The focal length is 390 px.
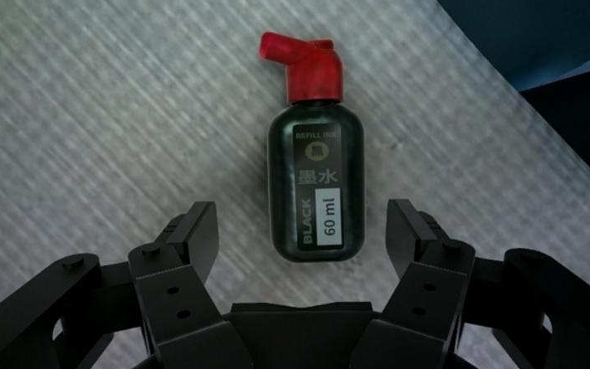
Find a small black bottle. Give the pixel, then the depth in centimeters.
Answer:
(316,188), 18.7 centimeters

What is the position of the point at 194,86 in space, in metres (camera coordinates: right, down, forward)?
(-0.054, -0.052, 0.213)

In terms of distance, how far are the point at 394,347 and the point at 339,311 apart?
0.024 m

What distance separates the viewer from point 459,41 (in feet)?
0.687

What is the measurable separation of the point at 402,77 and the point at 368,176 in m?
0.055

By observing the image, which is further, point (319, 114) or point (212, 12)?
point (212, 12)

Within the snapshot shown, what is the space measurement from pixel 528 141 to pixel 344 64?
107 millimetres

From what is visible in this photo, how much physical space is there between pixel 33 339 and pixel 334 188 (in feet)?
0.431

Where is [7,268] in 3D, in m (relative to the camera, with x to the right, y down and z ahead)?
(-0.160, 0.047, 0.223)

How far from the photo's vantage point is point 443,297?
77 mm

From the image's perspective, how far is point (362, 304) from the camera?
0.087 m

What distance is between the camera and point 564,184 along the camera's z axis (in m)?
0.212

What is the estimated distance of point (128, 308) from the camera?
105 mm

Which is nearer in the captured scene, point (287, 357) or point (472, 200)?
point (287, 357)

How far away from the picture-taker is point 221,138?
215 millimetres

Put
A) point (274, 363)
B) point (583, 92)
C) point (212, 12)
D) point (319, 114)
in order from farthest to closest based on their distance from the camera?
point (583, 92)
point (212, 12)
point (319, 114)
point (274, 363)

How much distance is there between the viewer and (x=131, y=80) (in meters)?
0.214

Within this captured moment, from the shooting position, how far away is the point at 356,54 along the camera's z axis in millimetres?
210
